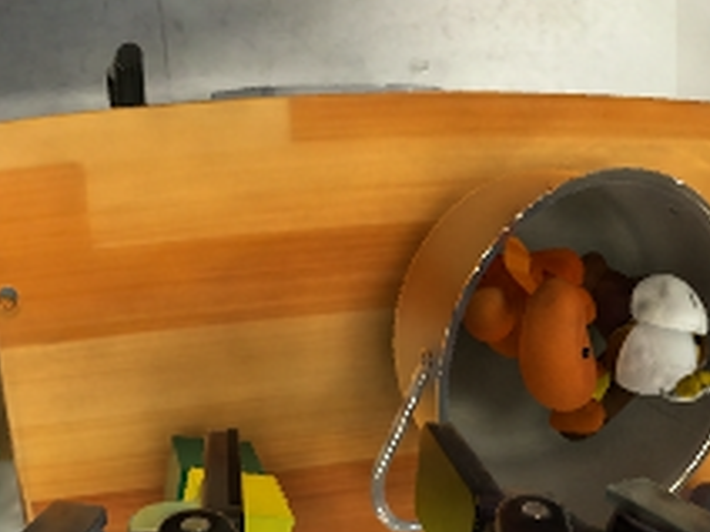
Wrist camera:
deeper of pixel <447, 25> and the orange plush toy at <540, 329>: pixel <447, 25>
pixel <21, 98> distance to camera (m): 0.751
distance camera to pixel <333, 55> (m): 0.847
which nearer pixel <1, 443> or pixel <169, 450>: pixel <169, 450>
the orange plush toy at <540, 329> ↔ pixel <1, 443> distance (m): 0.261
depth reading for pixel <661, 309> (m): 0.258
